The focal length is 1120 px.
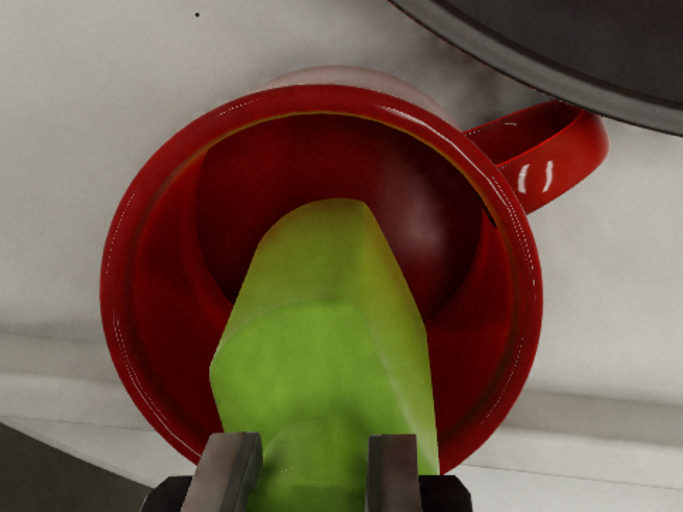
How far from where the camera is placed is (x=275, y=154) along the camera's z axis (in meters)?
0.30

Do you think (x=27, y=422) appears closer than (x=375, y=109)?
No

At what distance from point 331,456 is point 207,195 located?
158 mm

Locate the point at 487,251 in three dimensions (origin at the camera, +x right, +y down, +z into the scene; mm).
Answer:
(37, -1, 284)

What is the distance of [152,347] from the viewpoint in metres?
0.24

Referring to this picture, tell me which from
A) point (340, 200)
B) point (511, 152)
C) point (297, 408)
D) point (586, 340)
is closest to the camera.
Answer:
point (297, 408)

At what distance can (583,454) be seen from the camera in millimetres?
293

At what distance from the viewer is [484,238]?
0.29m

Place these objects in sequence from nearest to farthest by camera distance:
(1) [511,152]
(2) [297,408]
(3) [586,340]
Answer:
(2) [297,408] → (1) [511,152] → (3) [586,340]

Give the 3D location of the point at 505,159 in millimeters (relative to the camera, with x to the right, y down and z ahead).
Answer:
(42, -25, 283)

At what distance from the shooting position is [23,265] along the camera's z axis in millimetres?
311

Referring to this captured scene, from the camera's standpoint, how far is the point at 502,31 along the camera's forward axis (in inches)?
9.23

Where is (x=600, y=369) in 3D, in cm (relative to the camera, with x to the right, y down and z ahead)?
(7.3, 3.2, 31.4)

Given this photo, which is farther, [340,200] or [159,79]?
[159,79]

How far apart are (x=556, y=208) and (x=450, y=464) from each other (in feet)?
0.30

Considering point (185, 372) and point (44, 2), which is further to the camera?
point (44, 2)

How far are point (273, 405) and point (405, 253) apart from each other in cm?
13.9

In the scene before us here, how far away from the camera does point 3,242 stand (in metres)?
0.31

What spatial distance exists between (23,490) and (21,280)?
0.91 m

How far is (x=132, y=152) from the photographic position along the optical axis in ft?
0.99

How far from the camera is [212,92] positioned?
0.30 m

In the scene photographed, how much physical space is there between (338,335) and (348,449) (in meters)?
0.02

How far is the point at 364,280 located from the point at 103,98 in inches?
5.08
